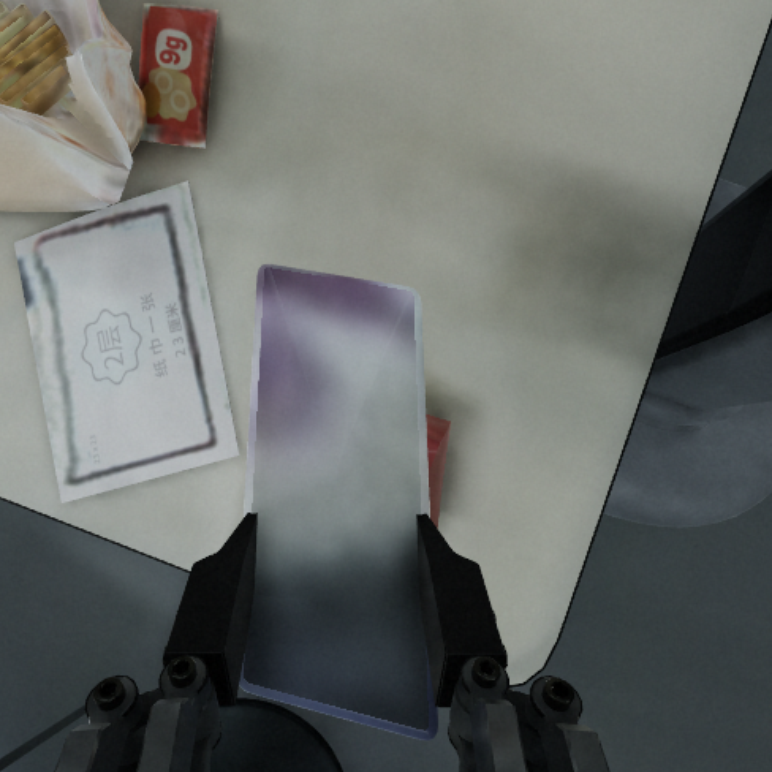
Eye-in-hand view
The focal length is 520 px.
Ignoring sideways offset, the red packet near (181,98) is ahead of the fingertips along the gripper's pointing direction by 26 cm.
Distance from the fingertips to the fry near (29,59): 33 cm.
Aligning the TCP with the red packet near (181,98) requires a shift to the left.
